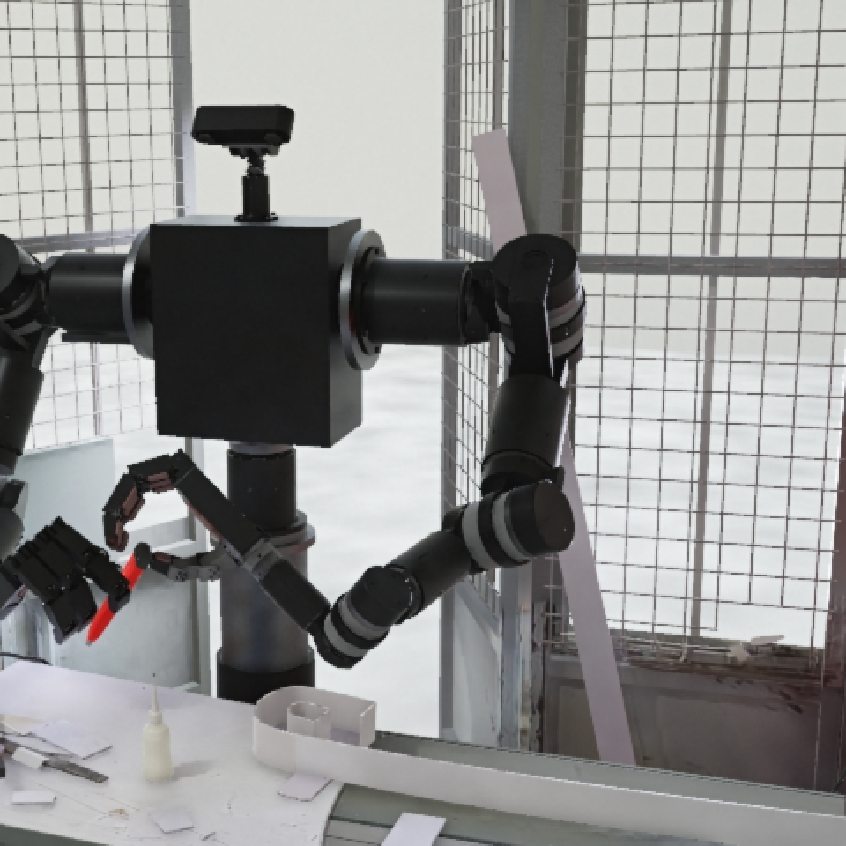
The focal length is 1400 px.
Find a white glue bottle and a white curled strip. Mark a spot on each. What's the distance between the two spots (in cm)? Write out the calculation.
White glue bottle: pixel (154, 755), depth ≈ 171.6 cm
White curled strip: pixel (312, 744), depth ≈ 171.3 cm
Difference across the image ≈ 19.4 cm
Depth difference = 171.6 - 171.3 = 0.3 cm
Distance = √(difference across the image² + depth difference²) = √(19.4² + 0.3²) = 19.4 cm
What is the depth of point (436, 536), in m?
1.893
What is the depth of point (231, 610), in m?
2.307
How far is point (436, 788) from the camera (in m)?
1.662
